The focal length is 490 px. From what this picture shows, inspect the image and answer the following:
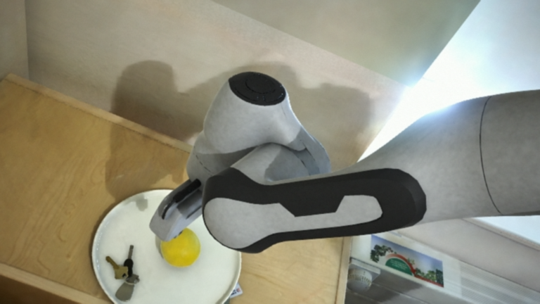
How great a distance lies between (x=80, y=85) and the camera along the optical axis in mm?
1160

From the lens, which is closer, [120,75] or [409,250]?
[120,75]

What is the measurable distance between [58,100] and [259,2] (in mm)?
479

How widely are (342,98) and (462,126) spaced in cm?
60.6

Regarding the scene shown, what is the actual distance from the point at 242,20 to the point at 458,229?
0.742m

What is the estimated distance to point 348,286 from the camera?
1.208 m

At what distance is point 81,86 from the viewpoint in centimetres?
116.1

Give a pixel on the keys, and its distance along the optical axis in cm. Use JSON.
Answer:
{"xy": [127, 290], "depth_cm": 82.9}

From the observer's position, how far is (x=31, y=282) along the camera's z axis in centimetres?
79.4

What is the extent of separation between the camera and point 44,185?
909 mm

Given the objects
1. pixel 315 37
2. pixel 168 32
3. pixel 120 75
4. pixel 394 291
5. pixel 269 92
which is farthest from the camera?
pixel 394 291

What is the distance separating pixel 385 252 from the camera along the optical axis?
1.235 metres

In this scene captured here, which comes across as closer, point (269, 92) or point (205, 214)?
point (205, 214)

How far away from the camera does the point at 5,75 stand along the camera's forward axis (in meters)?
1.064

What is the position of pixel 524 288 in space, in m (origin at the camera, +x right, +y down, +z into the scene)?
(0.681, 0.365, 1.318)

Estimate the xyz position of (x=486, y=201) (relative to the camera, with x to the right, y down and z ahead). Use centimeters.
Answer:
(18.4, 4.2, 41.7)

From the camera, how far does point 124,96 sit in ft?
3.783

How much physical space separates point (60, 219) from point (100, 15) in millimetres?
421
